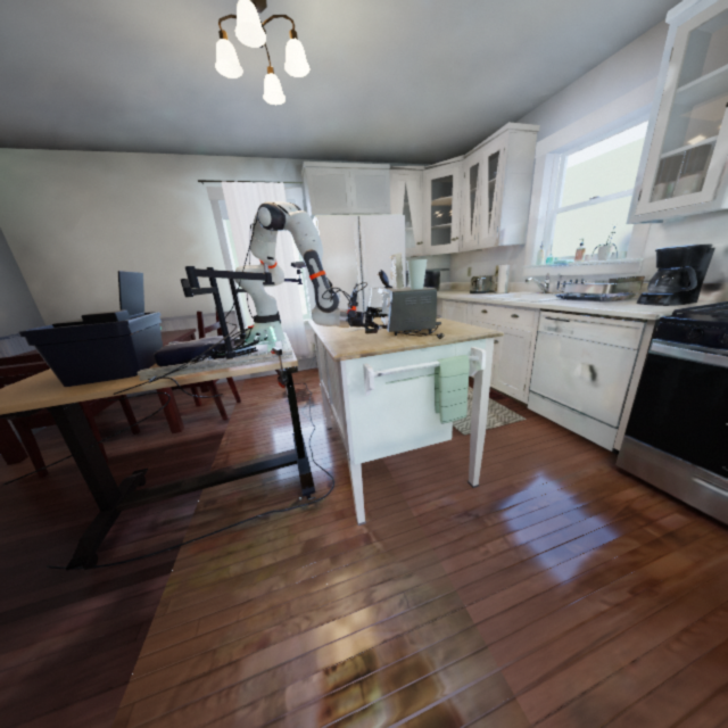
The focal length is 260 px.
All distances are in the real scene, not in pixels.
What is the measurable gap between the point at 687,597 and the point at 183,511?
2.266 metres

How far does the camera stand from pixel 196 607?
3.356 feet

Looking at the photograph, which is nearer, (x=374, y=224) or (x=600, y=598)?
(x=600, y=598)

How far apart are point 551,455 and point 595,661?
1066mm

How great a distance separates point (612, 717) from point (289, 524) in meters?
1.248

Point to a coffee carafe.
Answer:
(667, 280)

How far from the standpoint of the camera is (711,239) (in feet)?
4.935

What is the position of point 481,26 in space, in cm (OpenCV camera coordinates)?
(68.0, -194.8, 150.1)

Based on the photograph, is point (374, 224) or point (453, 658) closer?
point (453, 658)

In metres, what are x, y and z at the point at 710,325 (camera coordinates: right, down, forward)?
(1.474, -0.162, 1.106)

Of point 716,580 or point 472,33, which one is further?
point 472,33

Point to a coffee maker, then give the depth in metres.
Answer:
[666, 257], 1.470 metres

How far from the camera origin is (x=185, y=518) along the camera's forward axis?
1.425 metres

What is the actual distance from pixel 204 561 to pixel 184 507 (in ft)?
1.396

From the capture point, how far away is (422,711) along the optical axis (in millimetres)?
746

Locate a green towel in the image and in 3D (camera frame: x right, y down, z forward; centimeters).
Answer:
[456,375], at (40.3, 5.2, 113.0)

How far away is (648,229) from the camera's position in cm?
173.2

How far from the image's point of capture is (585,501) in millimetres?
1362

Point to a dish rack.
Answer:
(588,290)

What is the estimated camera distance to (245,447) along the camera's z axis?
6.565ft

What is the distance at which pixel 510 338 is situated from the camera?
2244 millimetres
